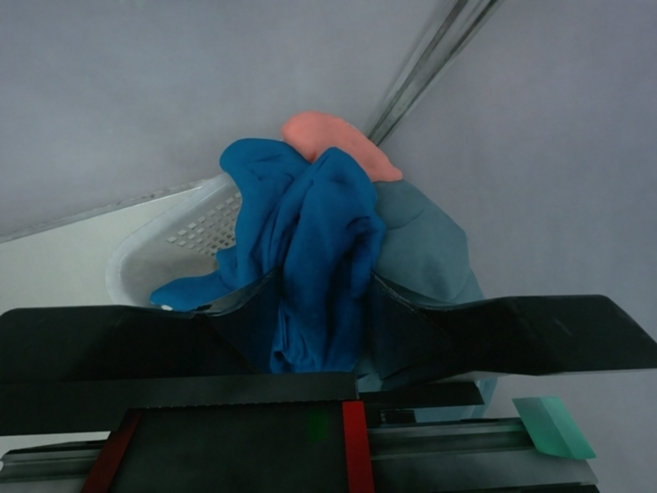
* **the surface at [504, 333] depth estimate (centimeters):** 3.6
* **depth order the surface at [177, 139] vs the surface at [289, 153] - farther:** surface at [177, 139]
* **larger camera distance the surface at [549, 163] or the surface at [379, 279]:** surface at [549, 163]
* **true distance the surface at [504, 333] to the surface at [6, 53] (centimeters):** 26.4
